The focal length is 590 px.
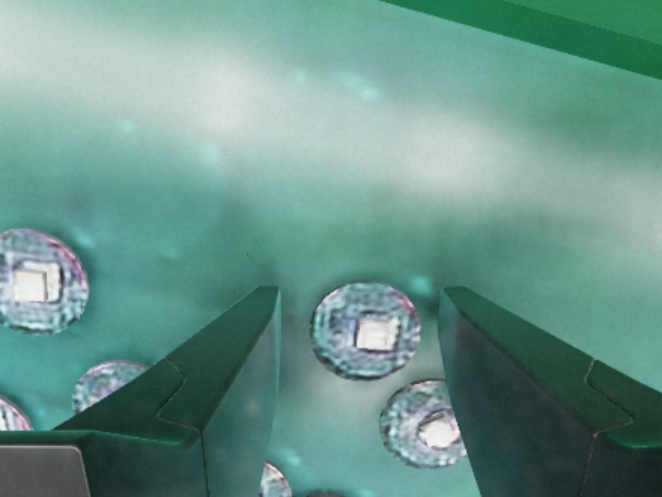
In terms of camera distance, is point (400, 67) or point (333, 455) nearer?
point (400, 67)

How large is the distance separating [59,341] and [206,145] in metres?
0.050

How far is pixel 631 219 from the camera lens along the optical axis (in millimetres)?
109

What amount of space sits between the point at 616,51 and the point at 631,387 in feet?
0.192

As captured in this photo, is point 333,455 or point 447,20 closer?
point 447,20

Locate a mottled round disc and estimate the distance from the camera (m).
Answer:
(373,339), 0.111 m

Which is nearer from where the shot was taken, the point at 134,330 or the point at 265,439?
the point at 265,439

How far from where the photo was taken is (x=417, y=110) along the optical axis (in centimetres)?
10.1

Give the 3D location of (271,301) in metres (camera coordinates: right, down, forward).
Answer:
(-0.010, 0.009, 0.098)

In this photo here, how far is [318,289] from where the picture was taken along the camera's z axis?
0.112 m

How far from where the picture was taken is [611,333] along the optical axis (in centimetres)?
11.7

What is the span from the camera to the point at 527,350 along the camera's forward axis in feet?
0.260

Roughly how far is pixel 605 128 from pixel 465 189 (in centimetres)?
2.5

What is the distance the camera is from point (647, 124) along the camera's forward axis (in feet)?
0.340

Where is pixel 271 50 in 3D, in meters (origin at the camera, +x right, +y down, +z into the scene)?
(-0.010, -0.033, 0.097)

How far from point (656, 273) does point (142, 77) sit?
0.327ft

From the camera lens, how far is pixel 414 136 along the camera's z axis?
0.103 m

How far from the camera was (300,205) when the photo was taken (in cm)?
10.6
